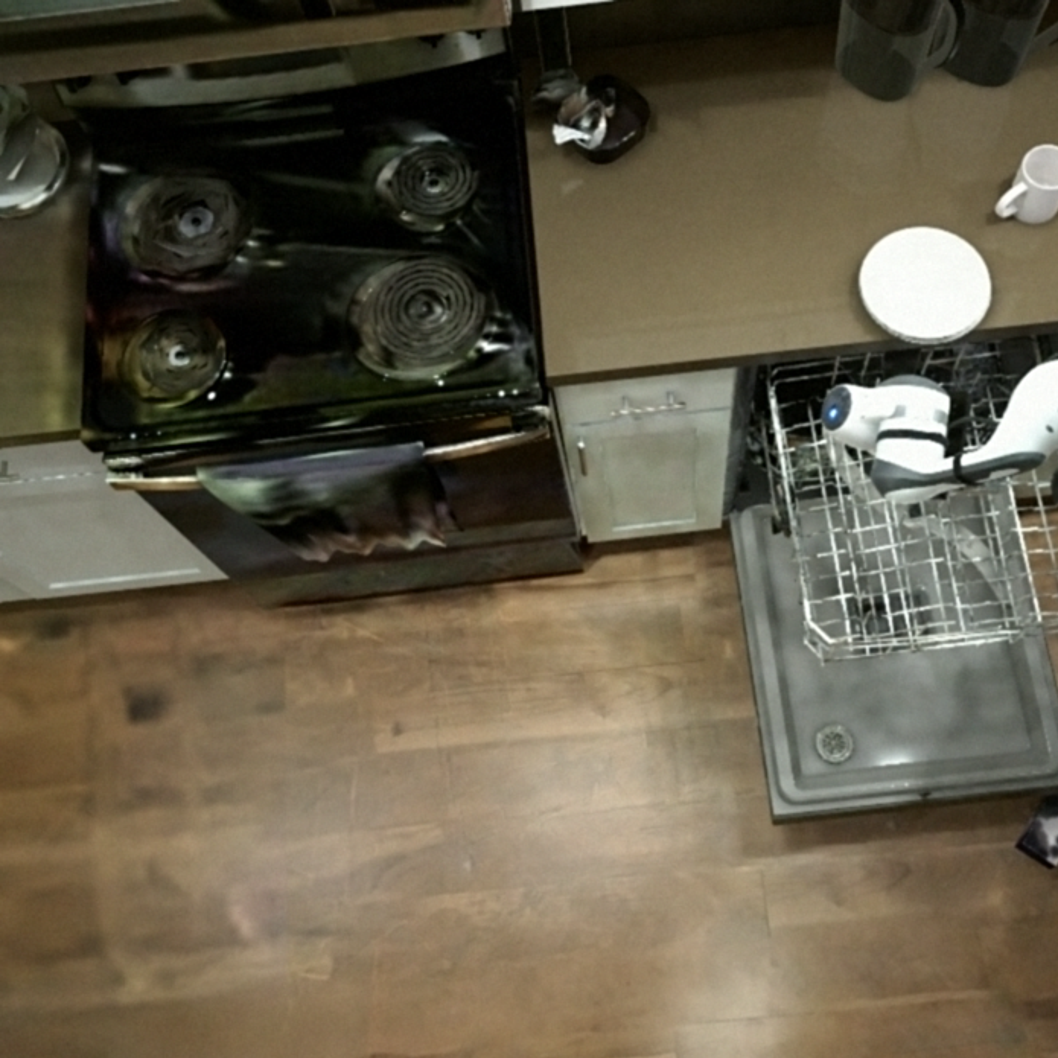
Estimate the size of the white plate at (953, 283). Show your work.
Physical size ≈ 20.1 cm
Edges: (860, 282), (989, 282)
Size in the image = 989 − 860 = 129 px
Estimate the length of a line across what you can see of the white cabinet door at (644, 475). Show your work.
Physical size ≈ 29.2 cm
Edges: (577, 483), (725, 467)
Size in the image = √((725 − 577)² + (483 − 467)²) = 149 px
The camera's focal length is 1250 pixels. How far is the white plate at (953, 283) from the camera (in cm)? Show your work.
Depth = focal length × physical size / size in the image = 1250 × 20.1 / 129 = 194.8 cm
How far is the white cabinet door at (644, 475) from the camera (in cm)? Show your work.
Depth = focal length × physical size / size in the image = 1250 × 29.2 / 149 = 245.0 cm
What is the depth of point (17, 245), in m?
2.170
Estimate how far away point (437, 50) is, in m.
2.043
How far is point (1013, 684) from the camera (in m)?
2.540
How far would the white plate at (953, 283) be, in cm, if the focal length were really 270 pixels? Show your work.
Depth = focal length × physical size / size in the image = 270 × 20.1 / 129 = 42.1 cm
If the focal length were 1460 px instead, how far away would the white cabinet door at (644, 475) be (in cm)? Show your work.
Depth = focal length × physical size / size in the image = 1460 × 29.2 / 149 = 286.1 cm
